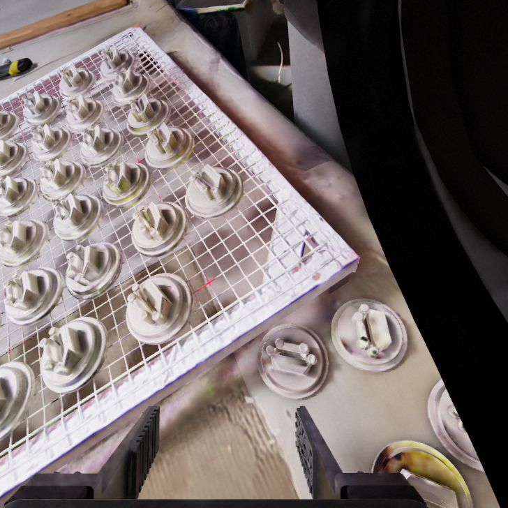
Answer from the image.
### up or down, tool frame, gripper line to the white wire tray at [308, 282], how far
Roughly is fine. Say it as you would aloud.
Up: three inches.

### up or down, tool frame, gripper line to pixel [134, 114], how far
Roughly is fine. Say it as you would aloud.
Up: eleven inches.

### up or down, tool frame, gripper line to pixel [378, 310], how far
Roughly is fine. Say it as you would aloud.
Up: two inches.

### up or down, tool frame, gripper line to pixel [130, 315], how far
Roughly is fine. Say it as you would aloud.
Up: two inches.

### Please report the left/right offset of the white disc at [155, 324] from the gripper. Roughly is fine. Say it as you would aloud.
Left: three inches.

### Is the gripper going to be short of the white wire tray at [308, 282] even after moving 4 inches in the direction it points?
No.

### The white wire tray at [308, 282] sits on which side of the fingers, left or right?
Right.

